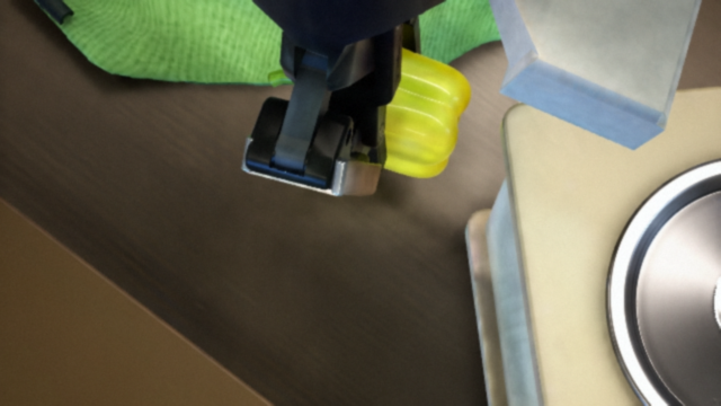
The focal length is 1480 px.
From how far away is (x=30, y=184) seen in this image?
0.567 m

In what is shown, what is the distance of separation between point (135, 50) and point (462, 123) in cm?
13.1

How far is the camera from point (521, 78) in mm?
345

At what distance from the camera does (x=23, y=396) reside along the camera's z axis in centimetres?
41.3

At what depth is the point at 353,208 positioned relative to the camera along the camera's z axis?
56.7cm

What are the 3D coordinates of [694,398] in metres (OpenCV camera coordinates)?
(0.098, 0.057, 0.432)

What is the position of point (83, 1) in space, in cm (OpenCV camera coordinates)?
(-10.9, -8.0, 58.5)

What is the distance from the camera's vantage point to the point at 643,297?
0.442 m

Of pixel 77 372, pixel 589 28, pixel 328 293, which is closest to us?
pixel 589 28

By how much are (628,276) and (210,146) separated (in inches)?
7.72

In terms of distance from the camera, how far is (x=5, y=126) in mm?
573

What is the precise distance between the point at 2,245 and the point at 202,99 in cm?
16.8

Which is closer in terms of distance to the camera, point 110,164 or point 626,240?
point 626,240

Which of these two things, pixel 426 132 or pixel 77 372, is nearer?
pixel 77 372

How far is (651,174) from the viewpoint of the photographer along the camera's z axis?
1.498 ft

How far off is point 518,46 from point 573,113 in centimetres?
2.1

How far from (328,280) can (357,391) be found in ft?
0.144

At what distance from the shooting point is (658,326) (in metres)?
0.439

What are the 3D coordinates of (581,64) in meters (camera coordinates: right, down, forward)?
(0.051, -0.032, 0.341)

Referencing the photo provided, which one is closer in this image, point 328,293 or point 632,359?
point 632,359

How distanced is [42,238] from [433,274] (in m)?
0.180

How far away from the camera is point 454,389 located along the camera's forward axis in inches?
21.52

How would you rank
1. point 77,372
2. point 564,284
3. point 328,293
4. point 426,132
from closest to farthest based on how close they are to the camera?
point 77,372
point 564,284
point 426,132
point 328,293
